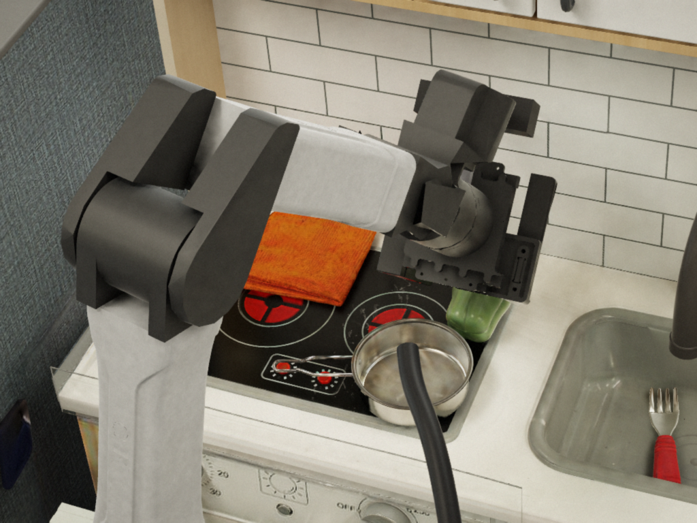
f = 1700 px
The camera is separated from the fork at (666, 472) by 4.5 ft.
distance from the surface at (495, 428) to the fork at (666, 472) is roughly 0.5 ft
The distance between the camera and the surface at (628, 188) comes out to 4.6 ft.
The camera sees the surface at (340, 9) at a depth of 4.6 ft.
The surface at (524, 344) lies at a distance from the surface at (229, 97) of about 1.1 ft.
The distance separating the surface at (628, 188) and the surface at (559, 165) is roughly 0.2 ft.
